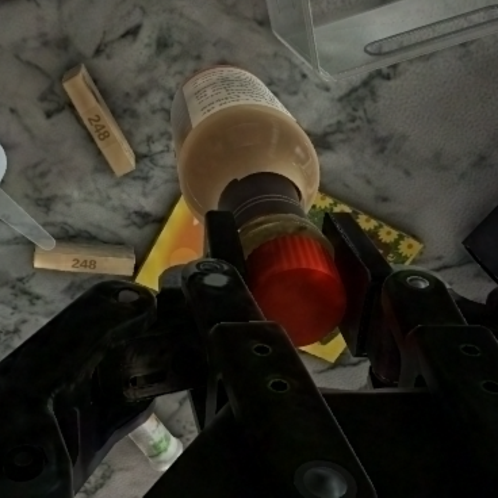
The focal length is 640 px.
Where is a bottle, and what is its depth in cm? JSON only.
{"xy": [233, 111], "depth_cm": 21.1}
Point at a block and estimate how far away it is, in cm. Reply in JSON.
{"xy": [83, 255], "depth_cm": 47.4}
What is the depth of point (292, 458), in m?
0.076
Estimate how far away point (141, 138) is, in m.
0.463
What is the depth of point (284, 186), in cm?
18.5
